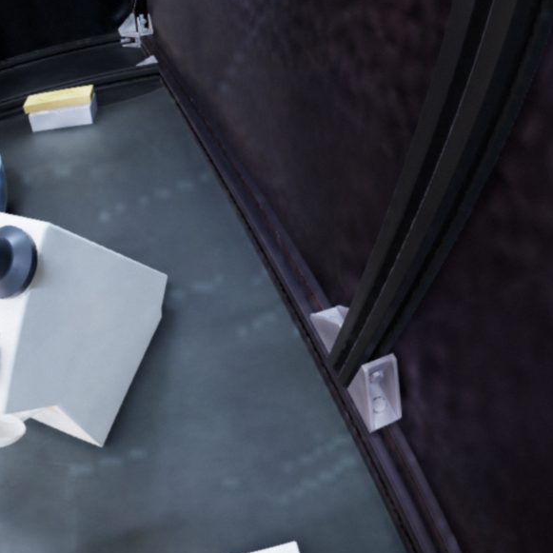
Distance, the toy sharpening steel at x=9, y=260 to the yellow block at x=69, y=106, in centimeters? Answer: 35 cm
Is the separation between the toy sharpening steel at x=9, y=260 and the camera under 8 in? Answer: yep
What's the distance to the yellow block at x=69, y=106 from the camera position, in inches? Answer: 15 in
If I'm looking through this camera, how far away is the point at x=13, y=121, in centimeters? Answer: 40 cm
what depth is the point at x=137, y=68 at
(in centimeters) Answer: 46 cm
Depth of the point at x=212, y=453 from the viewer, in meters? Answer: 0.21 m
